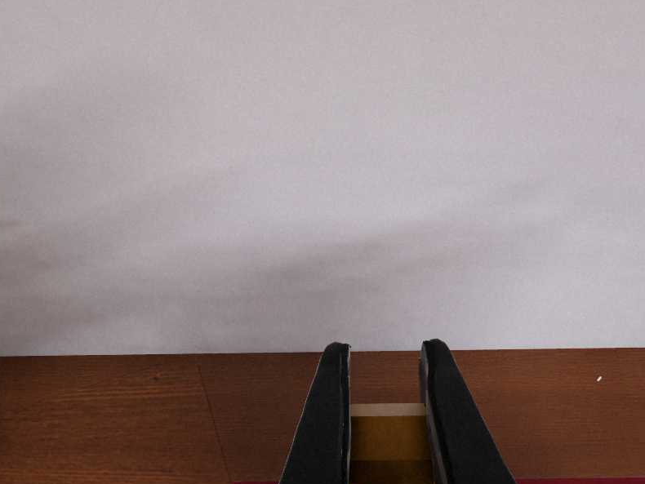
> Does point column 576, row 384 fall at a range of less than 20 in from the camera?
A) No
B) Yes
B)
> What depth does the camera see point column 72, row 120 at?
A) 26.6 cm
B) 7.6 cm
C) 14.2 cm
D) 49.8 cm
A)
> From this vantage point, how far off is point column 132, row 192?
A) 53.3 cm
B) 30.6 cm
B)
